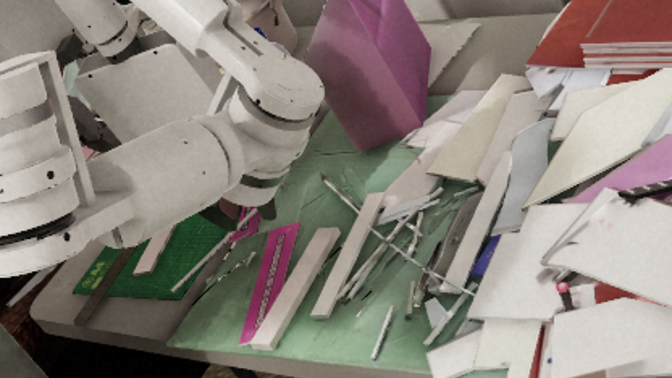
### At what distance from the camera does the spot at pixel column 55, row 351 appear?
Approx. 2.35 m.

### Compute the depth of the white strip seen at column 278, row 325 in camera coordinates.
Approx. 1.91 m.

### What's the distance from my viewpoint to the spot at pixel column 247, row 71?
Approx. 1.67 m.

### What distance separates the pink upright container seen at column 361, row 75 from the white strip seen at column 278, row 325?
Approx. 0.35 m.

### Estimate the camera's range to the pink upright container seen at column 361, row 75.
Approx. 2.04 m.

